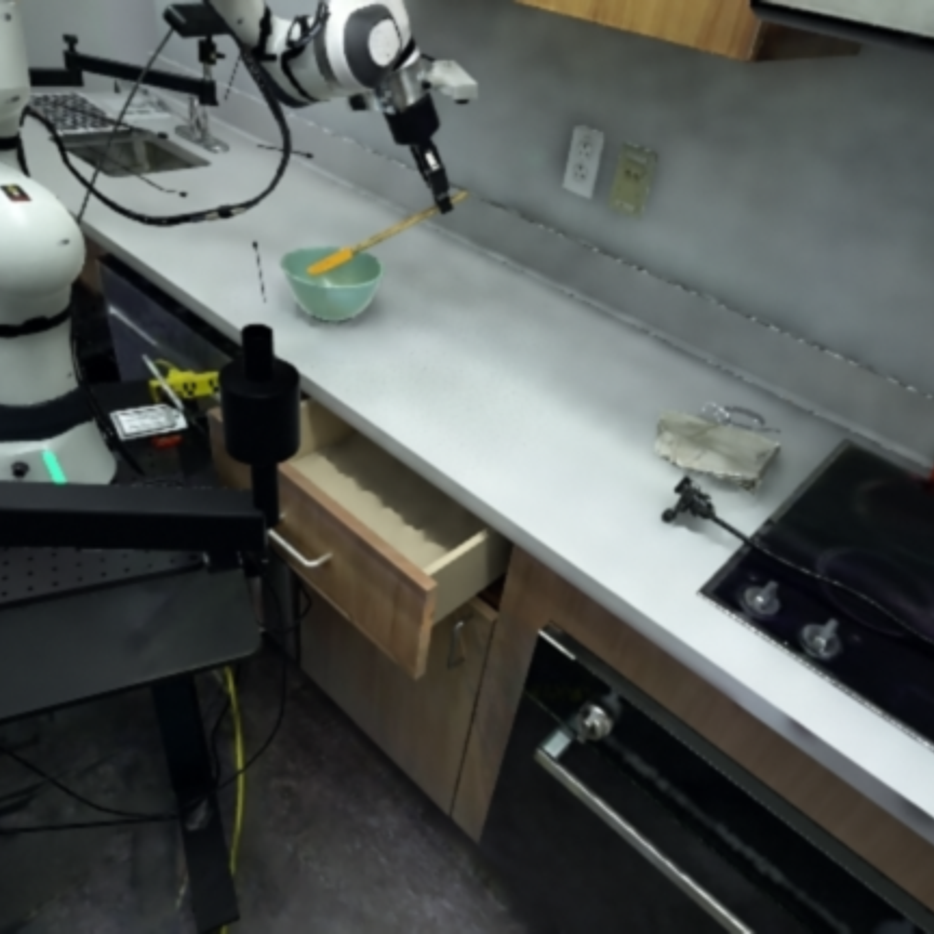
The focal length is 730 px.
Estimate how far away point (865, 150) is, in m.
1.051
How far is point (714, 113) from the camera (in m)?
1.171
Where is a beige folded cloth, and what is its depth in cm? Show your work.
Location: (690, 448)
Opposite edges: (657, 429), (767, 468)
Span in pixels = sqrt((767 - 657)^2 + (468 - 429)^2) = 117 px
Real span ≈ 16.8 cm
Depth = focal length * real span / span in pixels = 730 * 16.8 / 117 = 104.8 cm
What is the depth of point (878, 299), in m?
1.114
